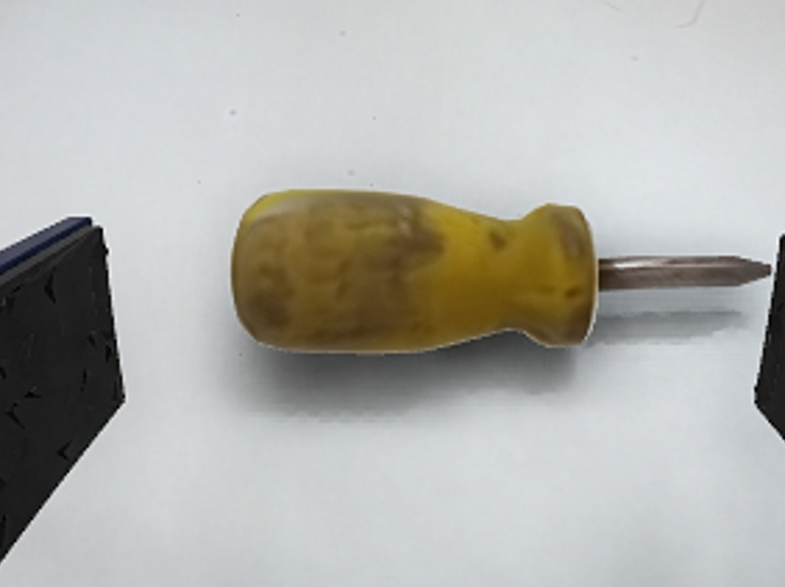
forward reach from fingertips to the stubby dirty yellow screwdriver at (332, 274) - 25 millimetres.
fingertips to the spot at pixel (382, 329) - 30 millimetres.
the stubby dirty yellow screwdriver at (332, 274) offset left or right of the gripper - Left by 17 millimetres.
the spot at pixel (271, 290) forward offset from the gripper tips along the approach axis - 24 millimetres.
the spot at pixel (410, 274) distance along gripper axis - 27 millimetres.
